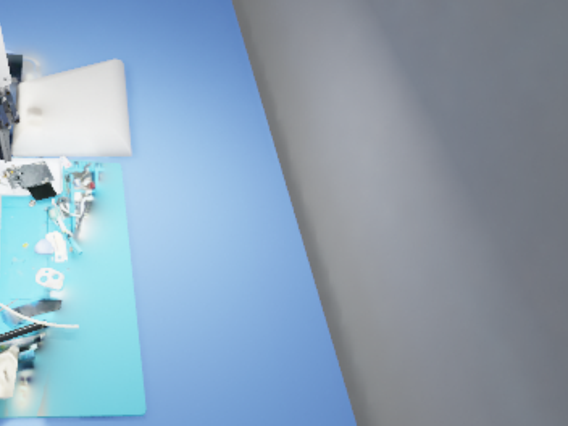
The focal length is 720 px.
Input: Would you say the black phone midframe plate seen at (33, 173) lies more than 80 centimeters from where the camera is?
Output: yes
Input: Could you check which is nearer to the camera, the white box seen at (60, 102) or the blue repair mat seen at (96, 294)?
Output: Pretty sure it's the blue repair mat.
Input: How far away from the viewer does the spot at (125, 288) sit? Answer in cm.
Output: 104.3 centimeters or so.
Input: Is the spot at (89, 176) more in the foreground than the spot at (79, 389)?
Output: no
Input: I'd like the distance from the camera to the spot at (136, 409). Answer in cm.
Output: I'd say 93.0 centimeters.
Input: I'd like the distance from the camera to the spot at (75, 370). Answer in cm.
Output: Its depth is about 93.6 centimeters.
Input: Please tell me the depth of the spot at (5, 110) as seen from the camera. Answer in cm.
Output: Estimated at 107.2 centimeters.
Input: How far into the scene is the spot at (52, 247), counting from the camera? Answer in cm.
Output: It's roughly 103.8 centimeters from the lens.
